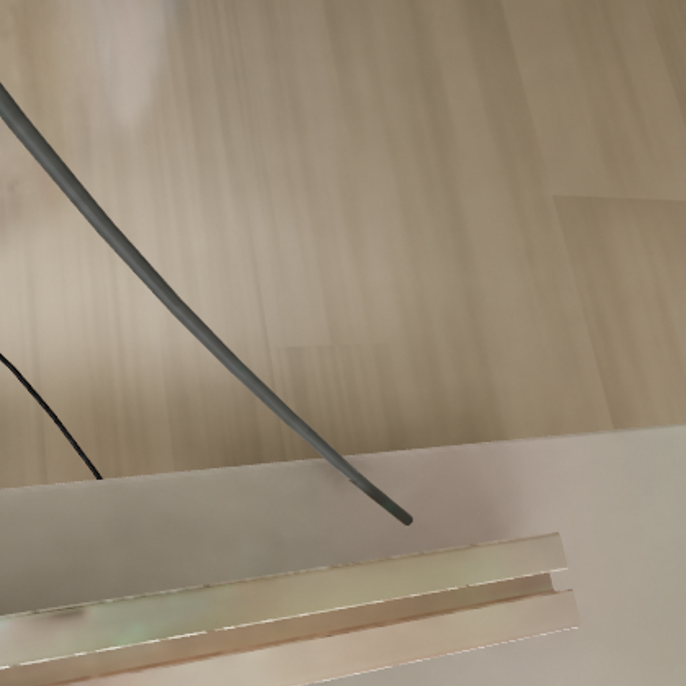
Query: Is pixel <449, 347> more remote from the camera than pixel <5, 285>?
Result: Yep.
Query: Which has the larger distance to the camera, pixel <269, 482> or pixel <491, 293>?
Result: Pixel <491, 293>.
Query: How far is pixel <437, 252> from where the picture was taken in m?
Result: 1.34 metres.
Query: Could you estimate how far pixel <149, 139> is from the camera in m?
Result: 1.17 metres.
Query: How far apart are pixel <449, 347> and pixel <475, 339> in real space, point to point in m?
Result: 0.06 metres.
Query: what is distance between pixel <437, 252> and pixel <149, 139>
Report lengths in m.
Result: 0.57 metres.
